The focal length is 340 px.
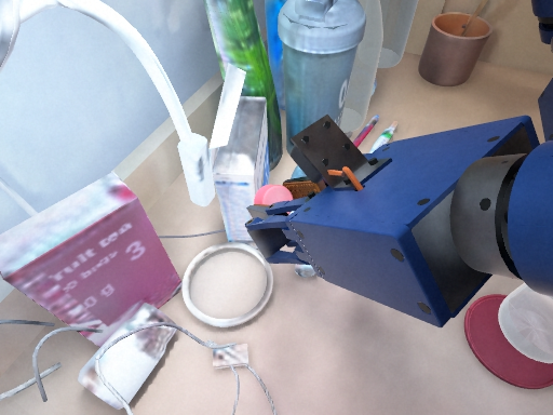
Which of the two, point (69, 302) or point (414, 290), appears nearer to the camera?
point (414, 290)

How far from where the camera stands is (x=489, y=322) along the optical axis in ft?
1.166

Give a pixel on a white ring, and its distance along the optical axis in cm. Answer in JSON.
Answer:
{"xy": [229, 280], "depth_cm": 39.2}

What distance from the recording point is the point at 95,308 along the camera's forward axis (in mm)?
299

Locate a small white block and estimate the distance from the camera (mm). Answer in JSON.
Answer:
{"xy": [232, 357], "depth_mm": 331}

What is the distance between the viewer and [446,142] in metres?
0.154

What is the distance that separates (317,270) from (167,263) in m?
0.200

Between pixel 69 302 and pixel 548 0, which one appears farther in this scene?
pixel 548 0

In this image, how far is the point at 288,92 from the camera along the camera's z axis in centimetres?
43.1

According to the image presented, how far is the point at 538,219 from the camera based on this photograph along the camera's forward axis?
89 millimetres

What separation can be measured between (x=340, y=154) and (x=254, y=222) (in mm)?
74

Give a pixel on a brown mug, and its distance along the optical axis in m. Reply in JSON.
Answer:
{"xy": [446, 55], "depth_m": 0.575}

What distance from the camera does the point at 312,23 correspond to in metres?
0.347

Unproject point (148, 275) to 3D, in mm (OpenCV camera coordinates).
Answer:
(-122, 64, 325)

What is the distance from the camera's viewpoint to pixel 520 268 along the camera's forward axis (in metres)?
0.098

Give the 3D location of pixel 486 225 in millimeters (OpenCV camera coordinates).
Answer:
(64, 5, 105)

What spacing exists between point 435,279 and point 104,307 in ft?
0.951

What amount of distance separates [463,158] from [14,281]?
27.1 cm

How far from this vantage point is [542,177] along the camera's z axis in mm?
91
